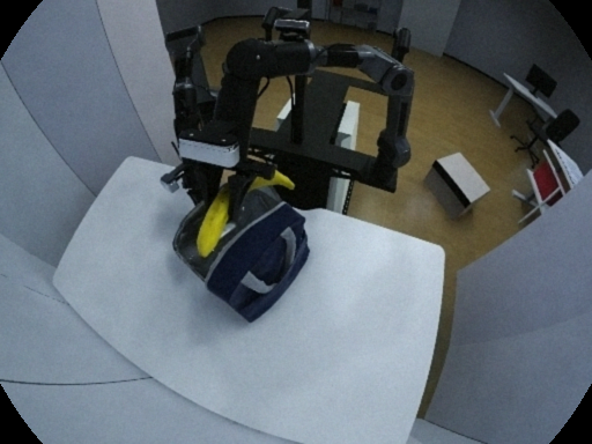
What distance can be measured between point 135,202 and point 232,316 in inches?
19.76

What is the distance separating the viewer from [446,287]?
1.288 metres

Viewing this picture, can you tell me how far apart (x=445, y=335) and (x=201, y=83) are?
176.8 centimetres

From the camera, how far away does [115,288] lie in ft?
1.656

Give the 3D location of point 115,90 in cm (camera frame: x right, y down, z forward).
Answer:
(-80.9, -58.7, 69.6)

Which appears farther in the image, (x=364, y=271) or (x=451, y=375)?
(x=451, y=375)

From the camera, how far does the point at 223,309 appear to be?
19.92 inches

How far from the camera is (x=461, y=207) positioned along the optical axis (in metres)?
1.405

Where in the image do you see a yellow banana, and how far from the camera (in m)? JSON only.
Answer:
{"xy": [217, 211], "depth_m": 0.319}

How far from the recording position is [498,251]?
3.066 feet

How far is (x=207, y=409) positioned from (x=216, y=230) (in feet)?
1.453

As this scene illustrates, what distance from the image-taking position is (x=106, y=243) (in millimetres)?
570

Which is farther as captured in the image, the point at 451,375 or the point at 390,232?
the point at 451,375

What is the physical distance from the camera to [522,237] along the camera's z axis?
765 mm

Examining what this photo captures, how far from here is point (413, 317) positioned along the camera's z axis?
501 mm

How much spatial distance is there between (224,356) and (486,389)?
1.132m

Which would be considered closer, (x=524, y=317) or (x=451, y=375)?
(x=524, y=317)

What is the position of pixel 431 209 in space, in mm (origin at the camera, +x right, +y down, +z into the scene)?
(1051, -94, 1585)
